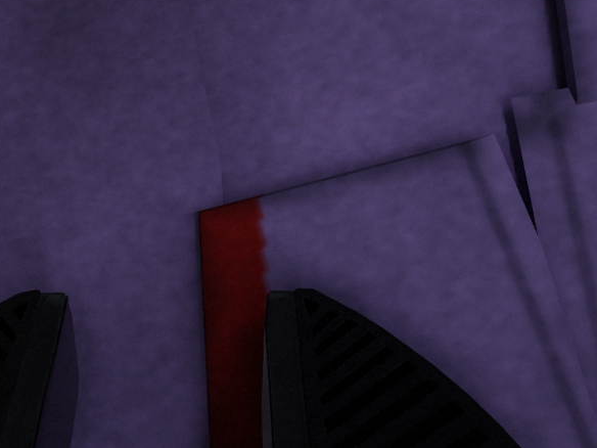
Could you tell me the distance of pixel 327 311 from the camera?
12.7cm

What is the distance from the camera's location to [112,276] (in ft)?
0.52

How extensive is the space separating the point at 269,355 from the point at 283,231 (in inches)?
1.47

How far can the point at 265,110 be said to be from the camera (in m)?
0.16

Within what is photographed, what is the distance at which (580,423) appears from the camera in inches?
5.16

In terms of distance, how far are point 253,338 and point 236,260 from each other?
16 mm

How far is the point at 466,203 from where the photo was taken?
14.3 cm

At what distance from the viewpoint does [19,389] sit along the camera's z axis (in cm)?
11.0

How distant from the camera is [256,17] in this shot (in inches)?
6.55

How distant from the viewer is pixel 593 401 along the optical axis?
0.434ft

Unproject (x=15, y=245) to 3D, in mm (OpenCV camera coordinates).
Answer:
(-61, 5, 161)

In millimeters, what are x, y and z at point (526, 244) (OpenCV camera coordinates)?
(40, 4, 140)

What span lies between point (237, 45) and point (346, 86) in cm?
2.6

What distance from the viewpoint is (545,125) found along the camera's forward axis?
14.3 centimetres

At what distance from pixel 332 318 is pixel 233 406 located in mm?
31

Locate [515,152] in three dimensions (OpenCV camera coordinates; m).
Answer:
(0.040, -0.013, 0.148)
